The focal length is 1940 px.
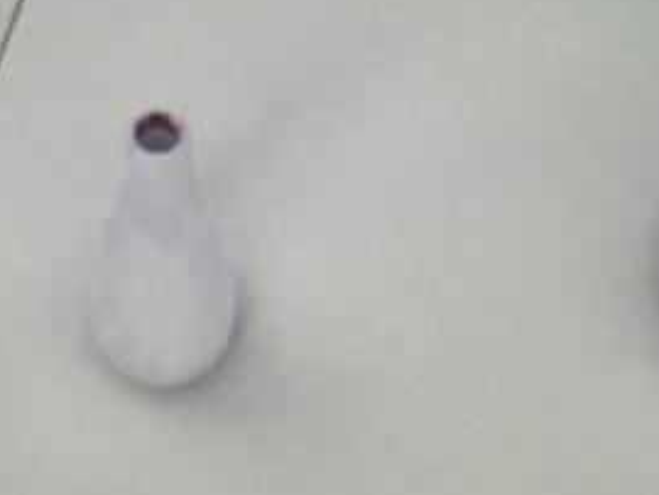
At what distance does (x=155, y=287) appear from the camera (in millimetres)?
611

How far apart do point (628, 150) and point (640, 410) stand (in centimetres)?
10.6

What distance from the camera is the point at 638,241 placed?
27.98 inches

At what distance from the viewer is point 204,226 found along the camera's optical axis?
23.71 inches

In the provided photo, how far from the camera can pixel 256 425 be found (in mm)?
666

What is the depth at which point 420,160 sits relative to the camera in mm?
722

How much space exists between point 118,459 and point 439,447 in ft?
0.360

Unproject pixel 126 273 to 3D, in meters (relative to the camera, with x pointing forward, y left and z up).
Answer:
(0.610, 0.064, -0.008)

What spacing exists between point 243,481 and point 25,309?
100 millimetres

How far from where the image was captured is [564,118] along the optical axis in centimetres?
73.5

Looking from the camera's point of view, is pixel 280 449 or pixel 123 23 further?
pixel 123 23

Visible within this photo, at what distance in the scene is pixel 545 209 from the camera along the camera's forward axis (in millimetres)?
715

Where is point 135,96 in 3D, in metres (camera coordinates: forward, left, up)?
(0.728, 0.073, 0.057)

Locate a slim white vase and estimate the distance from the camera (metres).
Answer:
[158,339], 0.633 metres

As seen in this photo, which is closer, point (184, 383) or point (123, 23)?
point (184, 383)

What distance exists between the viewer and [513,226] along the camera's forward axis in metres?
0.710

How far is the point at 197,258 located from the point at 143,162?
5.3 cm
